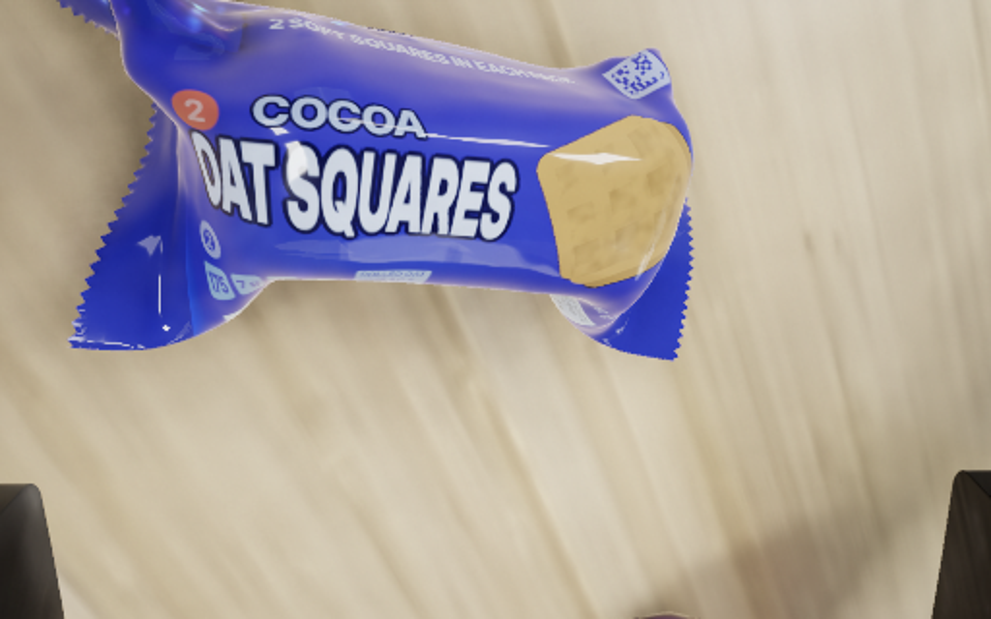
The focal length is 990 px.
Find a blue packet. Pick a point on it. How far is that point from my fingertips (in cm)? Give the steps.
Where the fingertips would meet: at (493, 512), depth ≈ 9.8 cm
Blue packet: at (258, 122), depth ≈ 15.3 cm
Ahead = object depth − fingertip depth = 15.3 − 9.8 = 5.5 cm
Right of the fingertips ≈ -3.6 cm
Down from the fingertips ≈ -4.9 cm
Distance = √(ahead² + right² + down²) = √(5.5² + (-3.6)² + (-4.9)²) = 8.2 cm
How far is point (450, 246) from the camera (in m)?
0.172
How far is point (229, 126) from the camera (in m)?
0.154
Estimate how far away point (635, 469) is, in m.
0.280
